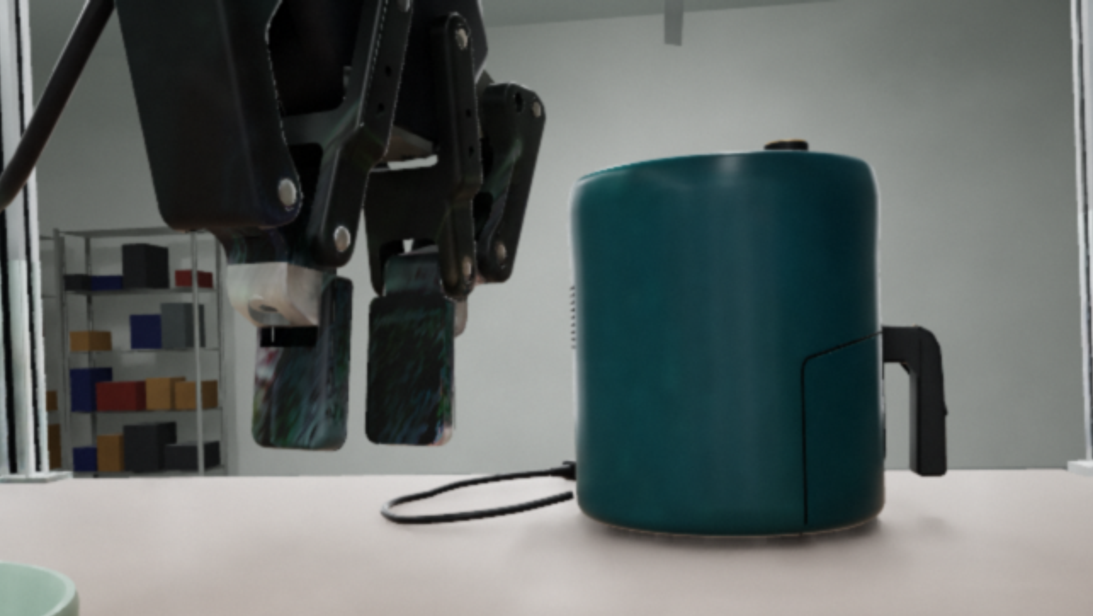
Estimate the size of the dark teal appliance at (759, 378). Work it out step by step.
Physical size ~ 25.1 cm
Opposite edges: (751, 151), (765, 537)
Apparent size = sqrt((765 - 751)**2 + (537 - 151)**2) = 386 px
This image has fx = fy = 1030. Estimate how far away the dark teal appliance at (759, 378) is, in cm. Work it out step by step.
Depth = focal length * physical size / apparent size = 1030 * 25.1 / 386 = 67.0 cm
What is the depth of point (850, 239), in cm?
69.2
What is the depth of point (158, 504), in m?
0.959
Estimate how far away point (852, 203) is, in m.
0.692
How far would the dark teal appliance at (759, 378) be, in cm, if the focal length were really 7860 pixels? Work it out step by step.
Depth = focal length * physical size / apparent size = 7860 * 25.1 / 386 = 511.1 cm
